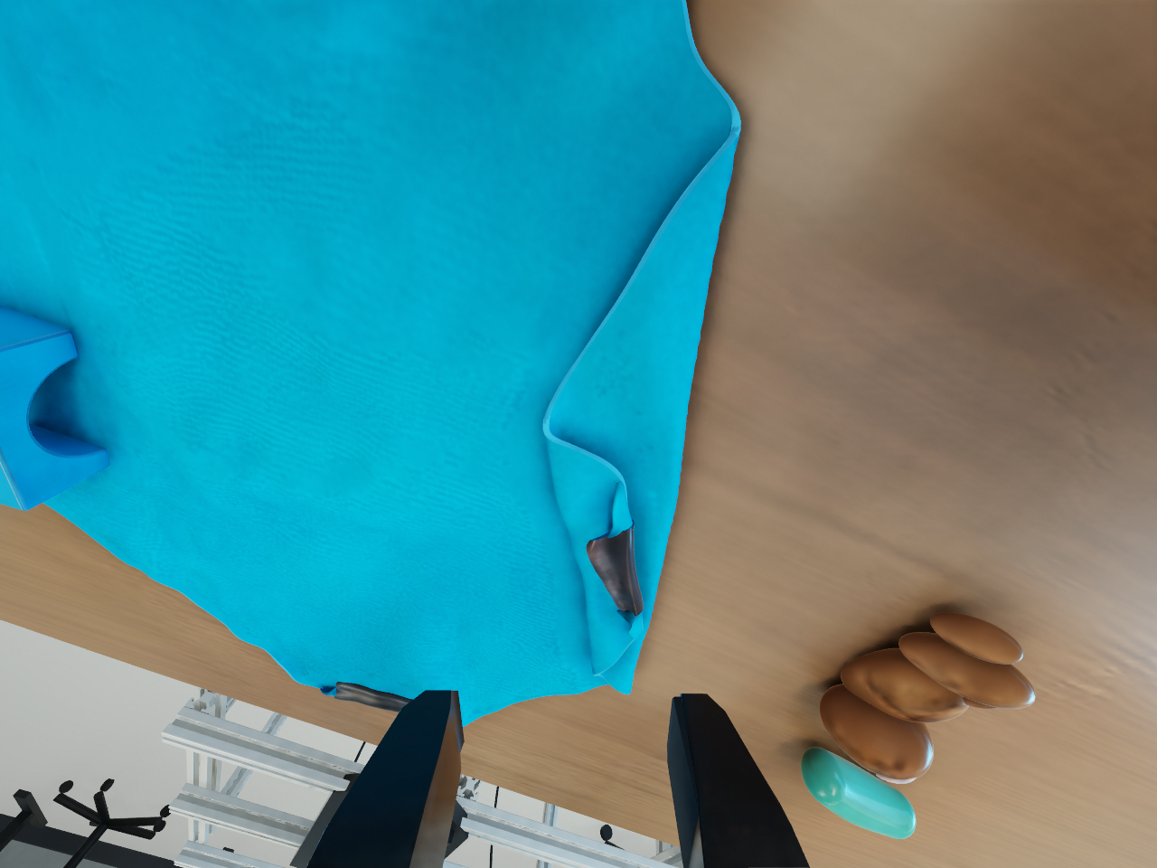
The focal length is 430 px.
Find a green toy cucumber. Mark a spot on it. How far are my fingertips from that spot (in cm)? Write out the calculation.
Where the fingertips would meet: at (565, 709), depth ≈ 11.1 cm
Green toy cucumber: at (875, 812), depth ≈ 21.2 cm
Forward = object depth - fingertip depth = 21.2 - 11.1 = 10.1 cm
Right of the fingertips ≈ 15.0 cm
Down from the fingertips ≈ 11.6 cm
Distance = √(forward² + right² + down²) = √(10.1² + 15.0² + 11.6²) = 21.5 cm
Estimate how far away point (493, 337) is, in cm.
12.6
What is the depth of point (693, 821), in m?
0.083
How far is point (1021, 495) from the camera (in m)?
0.141
